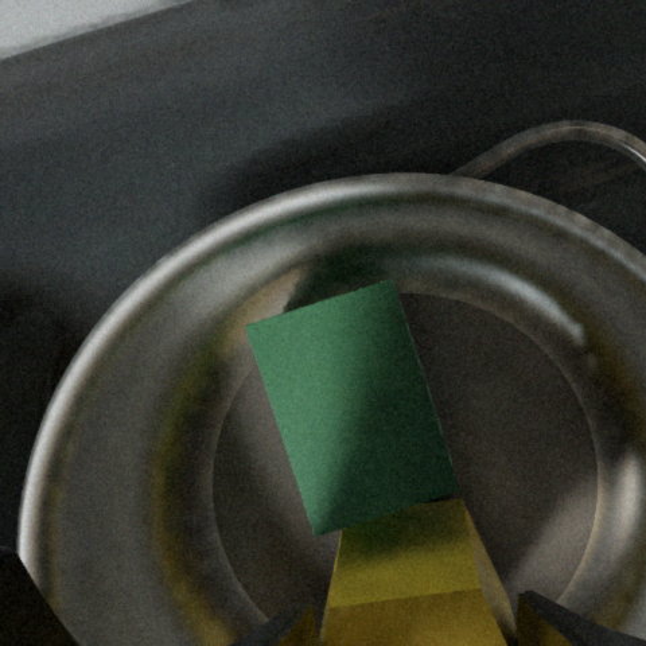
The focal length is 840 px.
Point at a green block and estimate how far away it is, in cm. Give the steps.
Location: (380, 462)
Opposite edges: (318, 301), (388, 513)
Size in the image = sqrt((388 - 318)**2 + (513 - 301)**2) = 223 px
Actual size ~ 3.8 cm
Depth = focal length * actual size / size in the image = 840 * 3.8 / 223 = 14.3 cm
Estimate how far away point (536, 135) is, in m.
0.14
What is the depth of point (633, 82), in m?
0.17
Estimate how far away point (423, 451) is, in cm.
14.4
